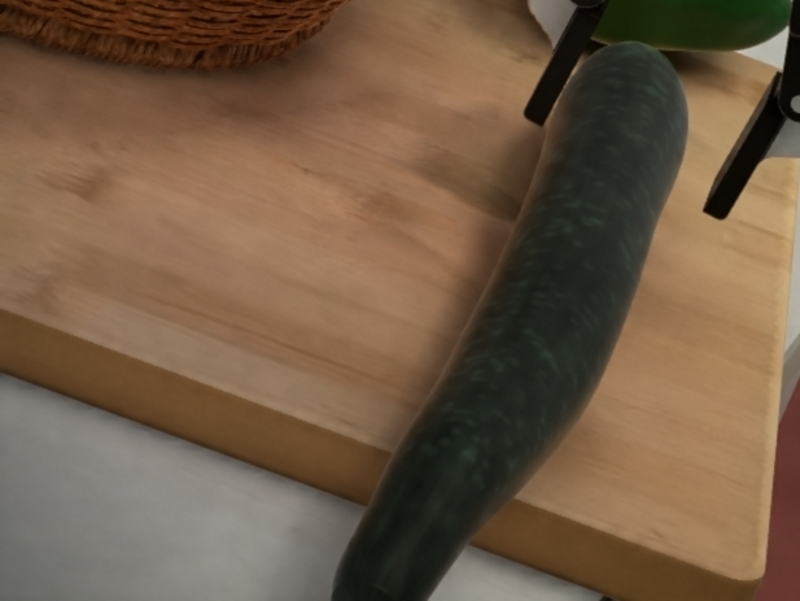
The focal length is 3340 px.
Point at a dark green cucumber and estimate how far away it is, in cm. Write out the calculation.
Location: (481, 425)
Endpoints: (472, 314), (602, 376)
Size in pixels = √((602 - 472)² + (376 - 314)²) = 144 px
Actual size ≈ 3.7 cm
Depth = focal length × actual size / size in pixels = 3340 × 3.7 / 144 = 85.8 cm
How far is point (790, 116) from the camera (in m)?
0.85
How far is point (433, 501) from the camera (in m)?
0.76
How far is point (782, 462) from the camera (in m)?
2.08
